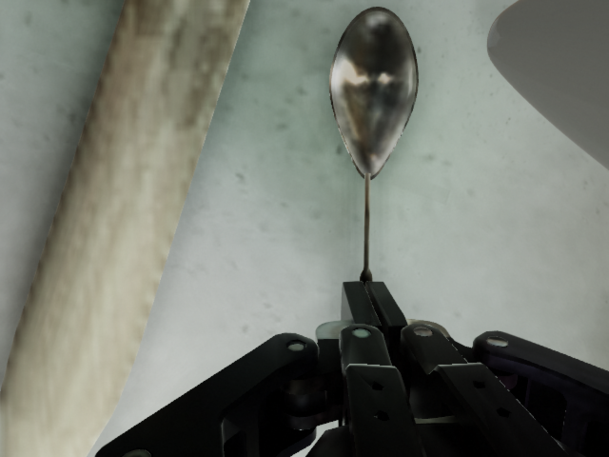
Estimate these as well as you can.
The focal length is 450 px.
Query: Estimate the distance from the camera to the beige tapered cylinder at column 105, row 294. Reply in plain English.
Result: Maybe 0.14 metres.
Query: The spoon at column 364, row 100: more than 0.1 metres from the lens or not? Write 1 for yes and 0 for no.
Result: 1
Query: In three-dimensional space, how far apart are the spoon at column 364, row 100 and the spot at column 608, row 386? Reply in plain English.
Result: Estimated: 0.10 metres.
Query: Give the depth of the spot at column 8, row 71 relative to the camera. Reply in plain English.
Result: It's roughly 0.15 metres from the lens.
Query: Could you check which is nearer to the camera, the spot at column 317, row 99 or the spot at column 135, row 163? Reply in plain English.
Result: The spot at column 135, row 163 is the nearer one.
